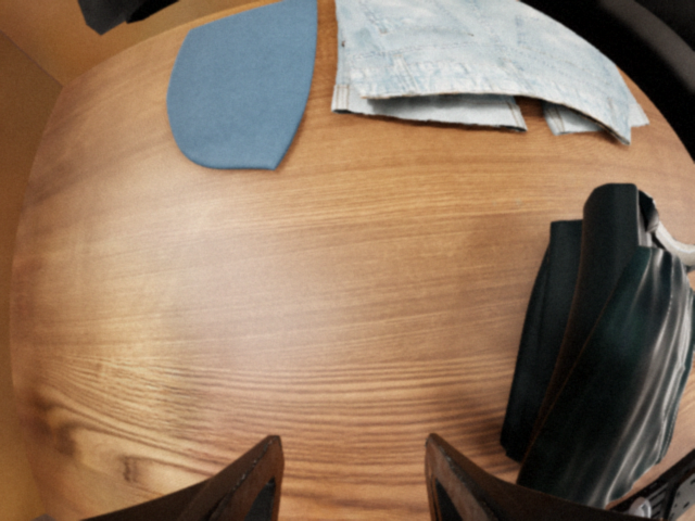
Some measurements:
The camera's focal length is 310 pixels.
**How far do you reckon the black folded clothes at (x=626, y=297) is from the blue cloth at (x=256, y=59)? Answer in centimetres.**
41.8cm

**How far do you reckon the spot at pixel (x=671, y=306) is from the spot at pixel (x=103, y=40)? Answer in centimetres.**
79.9cm

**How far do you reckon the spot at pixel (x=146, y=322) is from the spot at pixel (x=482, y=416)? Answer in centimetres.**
32.3cm

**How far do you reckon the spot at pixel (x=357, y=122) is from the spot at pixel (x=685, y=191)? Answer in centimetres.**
48.2cm

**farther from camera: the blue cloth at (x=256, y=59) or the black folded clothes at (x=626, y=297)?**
The blue cloth

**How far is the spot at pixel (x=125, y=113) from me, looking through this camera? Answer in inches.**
12.3in

